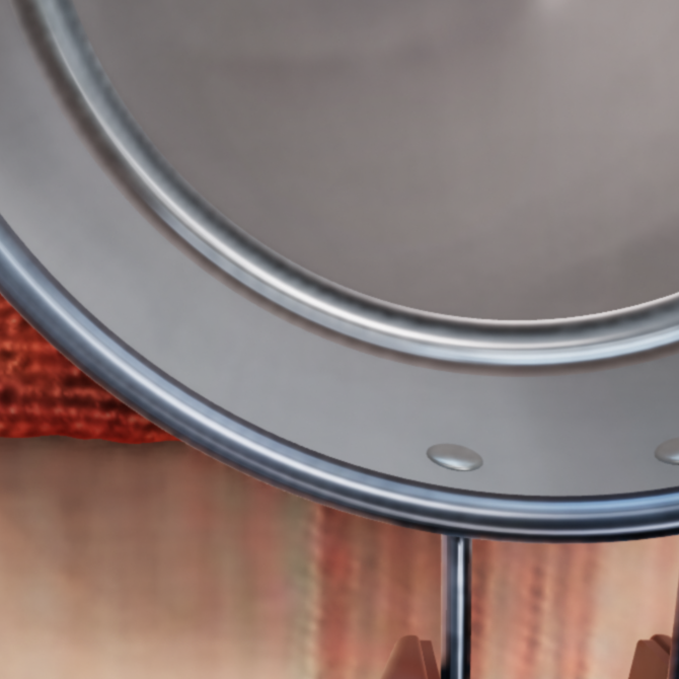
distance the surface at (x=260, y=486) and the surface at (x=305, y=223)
37mm
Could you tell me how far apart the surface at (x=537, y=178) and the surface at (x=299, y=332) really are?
25mm
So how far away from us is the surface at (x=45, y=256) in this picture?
85mm
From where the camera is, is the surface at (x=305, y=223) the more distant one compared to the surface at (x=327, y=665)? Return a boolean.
false
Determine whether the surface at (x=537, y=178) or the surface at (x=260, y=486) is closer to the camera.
the surface at (x=537, y=178)
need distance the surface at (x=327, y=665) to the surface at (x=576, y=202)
63mm
